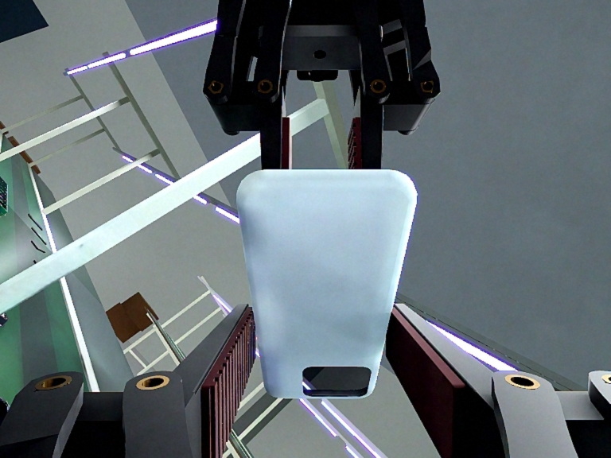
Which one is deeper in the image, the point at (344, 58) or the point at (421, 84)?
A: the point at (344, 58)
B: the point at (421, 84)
A: the point at (344, 58)
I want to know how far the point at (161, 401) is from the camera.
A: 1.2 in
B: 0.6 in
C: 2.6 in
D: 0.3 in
C: 2.6 in
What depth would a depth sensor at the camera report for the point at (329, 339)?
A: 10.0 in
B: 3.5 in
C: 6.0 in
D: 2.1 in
C: 6.0 in
